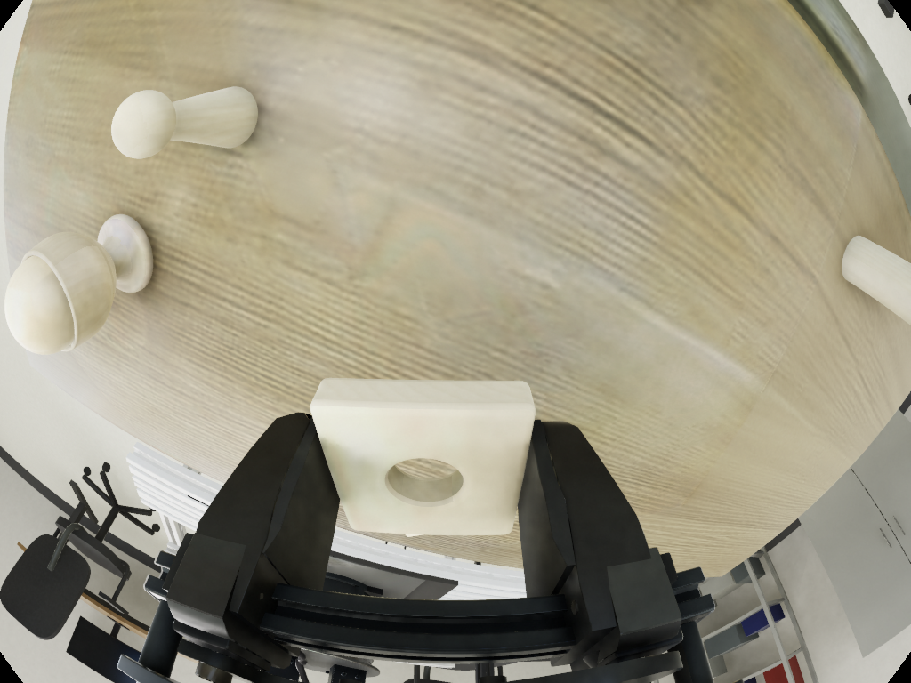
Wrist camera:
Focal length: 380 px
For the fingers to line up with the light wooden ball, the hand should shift 14.0 cm left.
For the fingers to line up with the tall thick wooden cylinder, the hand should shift 22.8 cm right.
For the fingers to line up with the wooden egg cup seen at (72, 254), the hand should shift 13.8 cm left.
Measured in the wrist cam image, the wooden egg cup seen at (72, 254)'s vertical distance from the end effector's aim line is 4.8 cm up.
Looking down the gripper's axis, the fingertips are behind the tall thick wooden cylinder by 4.7 cm.
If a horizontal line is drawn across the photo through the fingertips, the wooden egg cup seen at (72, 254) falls above it.
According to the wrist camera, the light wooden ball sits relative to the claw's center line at 3.0 cm up.
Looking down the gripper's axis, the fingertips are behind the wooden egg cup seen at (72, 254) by 3.2 cm.
